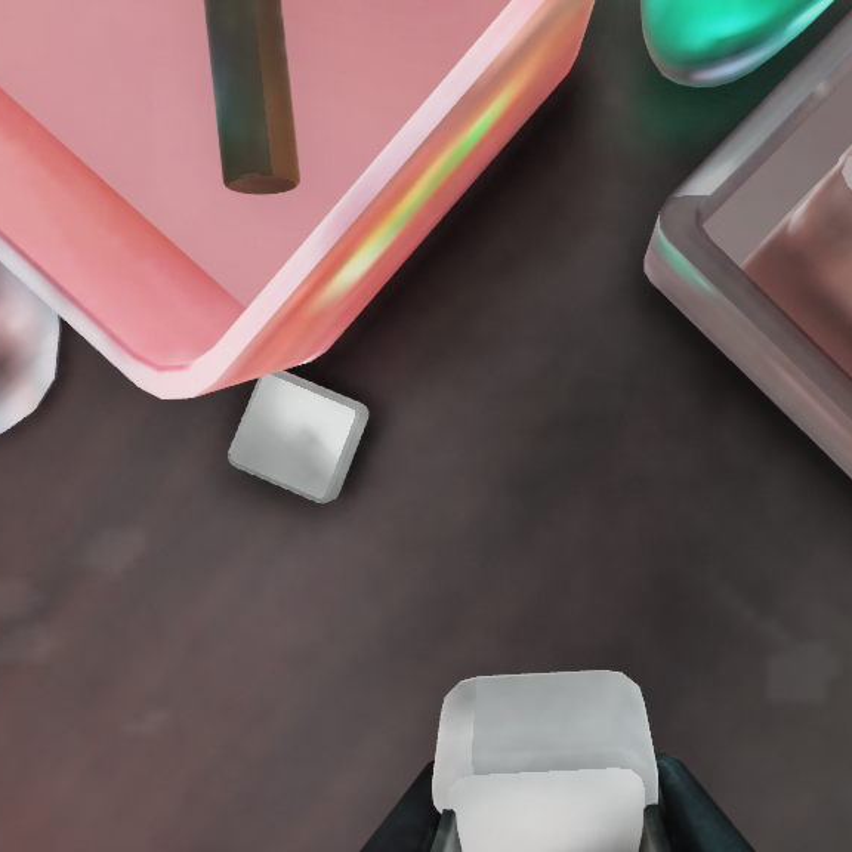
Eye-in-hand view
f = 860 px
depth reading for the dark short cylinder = 14.2 centimeters
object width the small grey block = 2.1 centimeters
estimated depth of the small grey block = 15.2 centimeters
